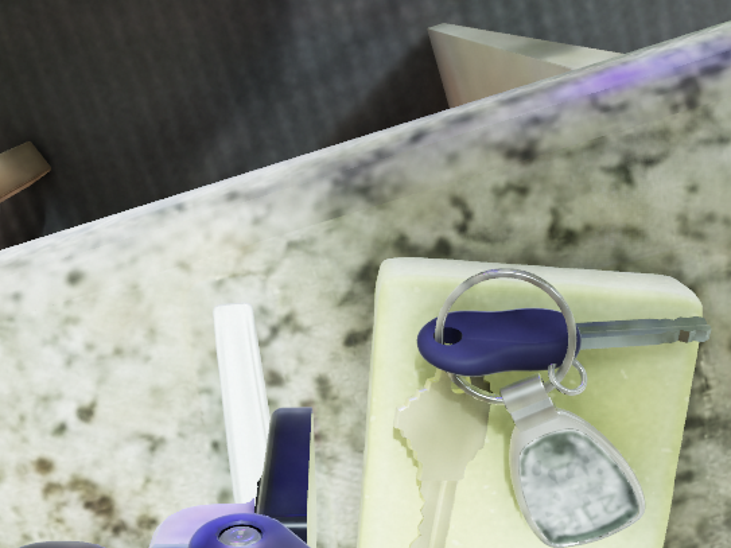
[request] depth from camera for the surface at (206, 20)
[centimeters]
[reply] 114.7 centimeters.
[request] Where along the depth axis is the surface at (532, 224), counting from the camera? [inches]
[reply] 8.7 inches.
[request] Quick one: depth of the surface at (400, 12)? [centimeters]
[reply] 114.9 centimeters.
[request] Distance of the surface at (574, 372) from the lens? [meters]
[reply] 0.210 meters.
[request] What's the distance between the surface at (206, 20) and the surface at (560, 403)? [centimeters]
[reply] 101.5 centimeters.
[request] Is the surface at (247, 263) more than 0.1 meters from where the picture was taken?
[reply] Yes.
